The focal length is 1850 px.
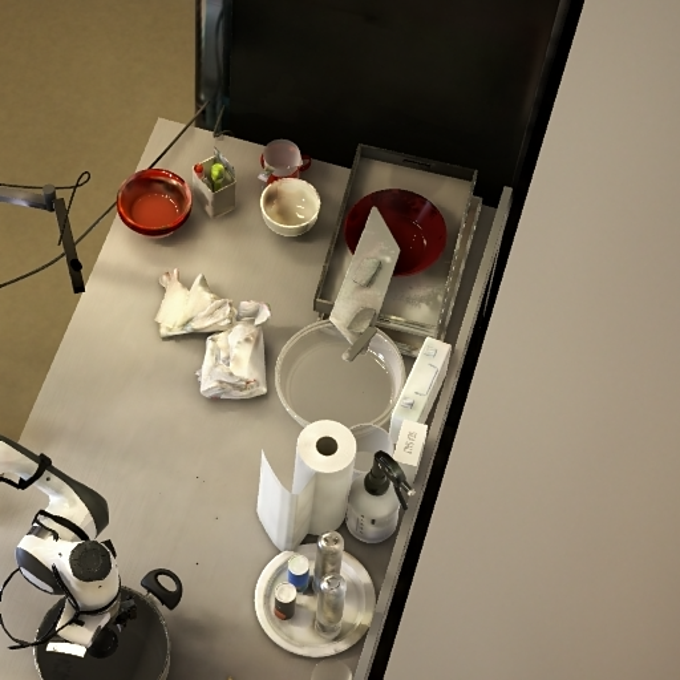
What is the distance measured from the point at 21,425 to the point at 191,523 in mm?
1247

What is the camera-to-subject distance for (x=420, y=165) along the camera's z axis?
399.9 cm

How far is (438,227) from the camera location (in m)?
3.895

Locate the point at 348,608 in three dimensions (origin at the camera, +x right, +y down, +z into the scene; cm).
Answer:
(1.7, 51.6, 355.8)

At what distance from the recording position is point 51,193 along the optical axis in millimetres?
3494

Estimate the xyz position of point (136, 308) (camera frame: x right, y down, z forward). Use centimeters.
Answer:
(-42.6, -6.5, 387.2)

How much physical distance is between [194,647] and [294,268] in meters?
0.869

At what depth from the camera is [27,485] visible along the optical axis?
3.096 m

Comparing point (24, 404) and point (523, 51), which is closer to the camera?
point (523, 51)

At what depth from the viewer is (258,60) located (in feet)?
13.006

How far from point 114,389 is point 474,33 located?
1020 mm

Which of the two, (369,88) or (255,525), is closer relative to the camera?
(255,525)

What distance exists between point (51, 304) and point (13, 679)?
1.657 metres

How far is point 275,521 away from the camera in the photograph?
3534 millimetres

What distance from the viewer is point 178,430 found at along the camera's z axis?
3.734 meters

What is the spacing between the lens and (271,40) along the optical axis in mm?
3895

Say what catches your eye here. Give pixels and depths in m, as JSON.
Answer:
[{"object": "spray bottle", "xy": [372, 501], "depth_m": 3.508}, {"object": "white bowl", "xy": [295, 214], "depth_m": 3.999}, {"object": "grey board", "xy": [368, 279], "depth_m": 3.797}, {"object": "shaker", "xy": [288, 594], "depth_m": 3.474}, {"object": "white paper towel roll", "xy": [282, 519], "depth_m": 3.495}]

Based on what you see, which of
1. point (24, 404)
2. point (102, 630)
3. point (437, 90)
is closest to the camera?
point (102, 630)
